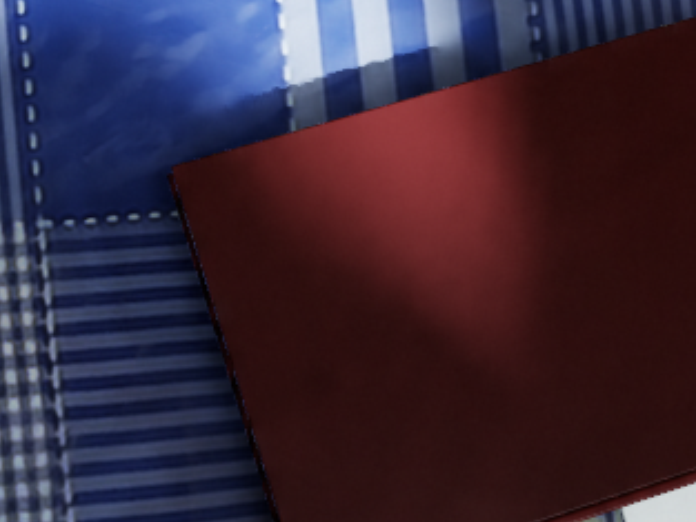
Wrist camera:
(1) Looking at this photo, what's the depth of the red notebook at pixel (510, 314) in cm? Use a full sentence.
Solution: The photo places the red notebook at pixel (510, 314) at a depth of 35.8 cm.
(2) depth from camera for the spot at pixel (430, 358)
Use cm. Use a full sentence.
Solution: In camera coordinates, the spot at pixel (430, 358) has a depth of 35.3 cm.
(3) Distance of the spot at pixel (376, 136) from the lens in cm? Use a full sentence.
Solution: From the lens, the spot at pixel (376, 136) is about 35.7 cm away.
